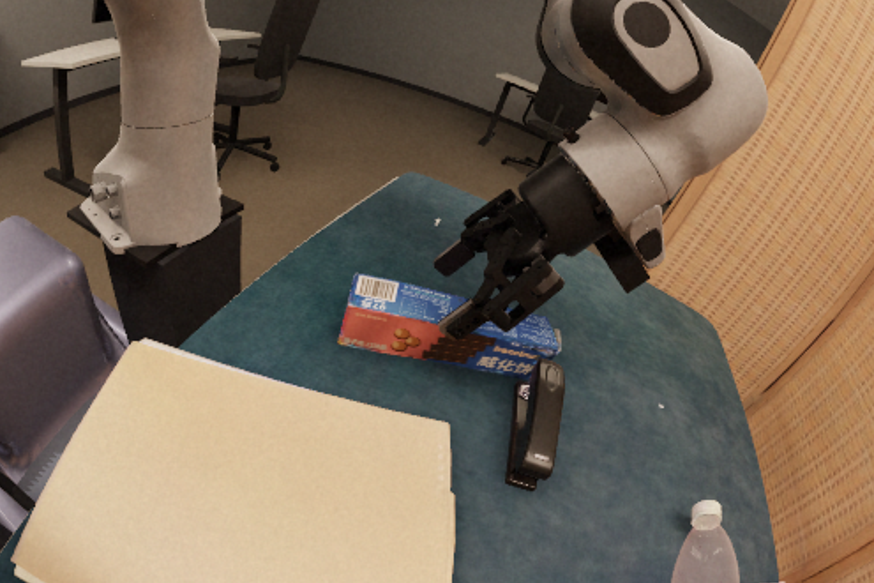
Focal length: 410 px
Query: Please tell me whether the manila folder or the black stapler is farther from the camera. Answer in a sentence.
Result: Of the manila folder and the black stapler, the one sitting further away is the black stapler.
Query: I'd like the real length of the black stapler, please. Round it. Answer in a sentence.
Result: From one end to the other, the black stapler is roughly 12 centimeters.
Query: how far apart the black stapler at (534, 465) and the manila folder at (248, 476)
Round it. Answer in a sentence.
Result: The distance separating the black stapler at (534, 465) and the manila folder at (248, 476) is roughly 21 centimeters.
